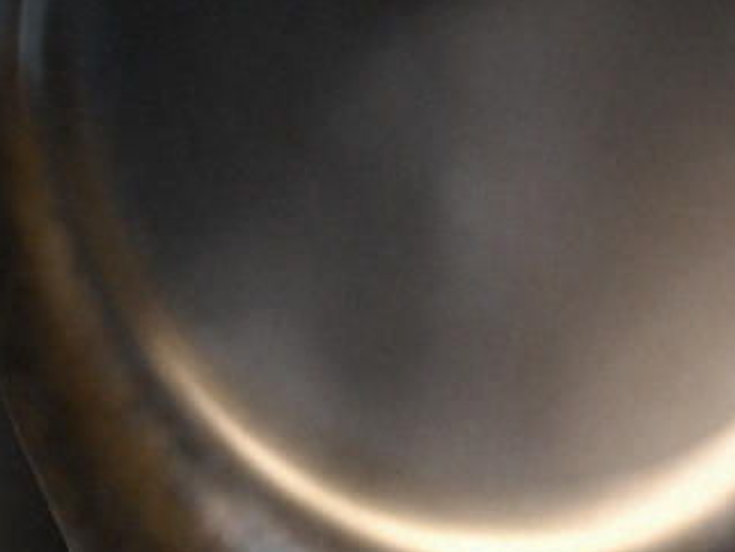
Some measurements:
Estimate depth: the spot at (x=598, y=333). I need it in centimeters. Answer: Close to 9.8 cm.
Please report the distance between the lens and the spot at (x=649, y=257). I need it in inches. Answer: 3.9 in.
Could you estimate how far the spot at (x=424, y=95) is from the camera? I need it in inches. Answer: It's about 4.1 in away.
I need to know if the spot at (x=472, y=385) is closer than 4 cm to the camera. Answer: No
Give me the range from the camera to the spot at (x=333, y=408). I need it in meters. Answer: 0.098 m or so.
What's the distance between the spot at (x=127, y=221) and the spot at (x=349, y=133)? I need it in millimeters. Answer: Close to 13 mm.
